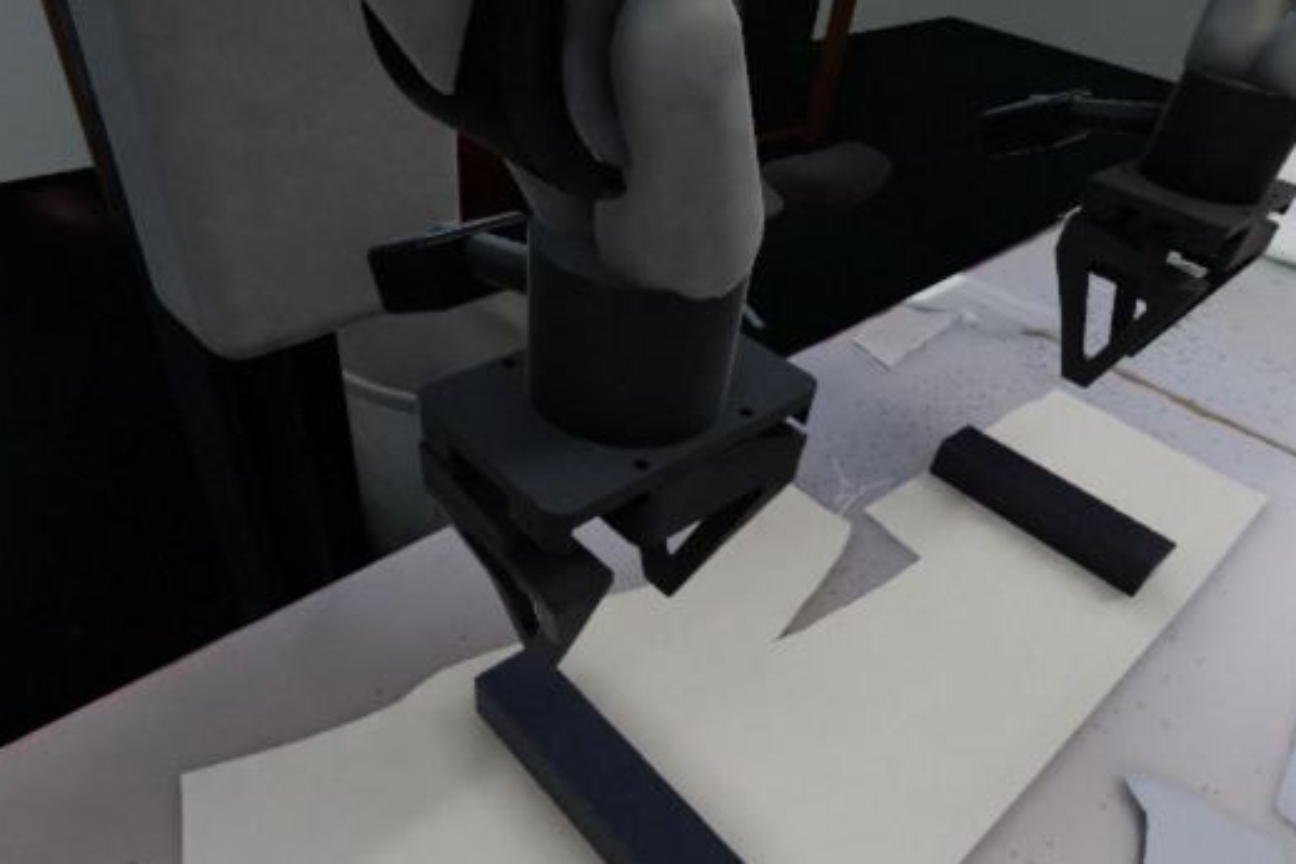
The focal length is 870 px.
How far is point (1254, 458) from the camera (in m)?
0.641
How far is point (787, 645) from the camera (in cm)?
46.0
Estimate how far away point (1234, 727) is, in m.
0.453
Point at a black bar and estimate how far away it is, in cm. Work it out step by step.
Location: (670, 832)
Edges: (570, 821), (643, 758)
Size in the image = sqrt((643 - 570)**2 + (821 - 758)**2) = 96 px
Real size ~ 4.0 cm
Depth = focal length * real size / size in the image = 870 * 4.0 / 96 = 36.2 cm
